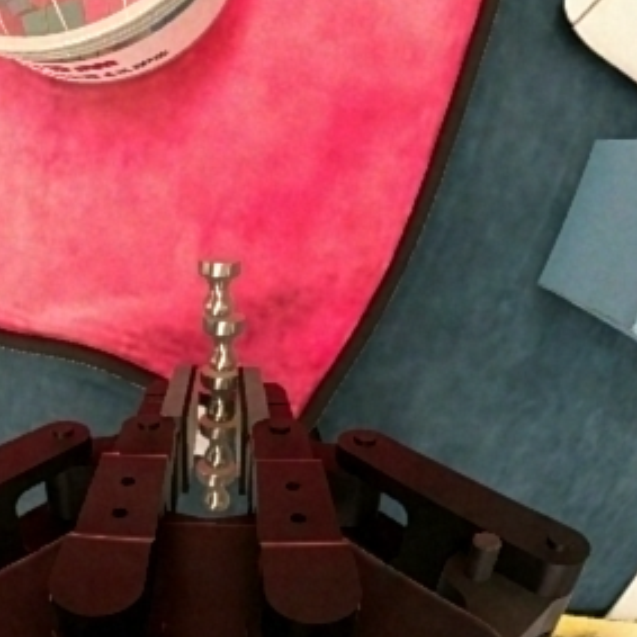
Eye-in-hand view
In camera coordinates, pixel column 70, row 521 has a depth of 10.4 cm.
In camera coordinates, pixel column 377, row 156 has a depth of 19.9 cm.
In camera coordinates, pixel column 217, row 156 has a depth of 19.0 cm.
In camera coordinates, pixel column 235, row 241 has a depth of 19.8 cm.
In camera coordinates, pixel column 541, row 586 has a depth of 7.7 cm.
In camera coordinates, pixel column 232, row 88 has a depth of 18.4 cm.
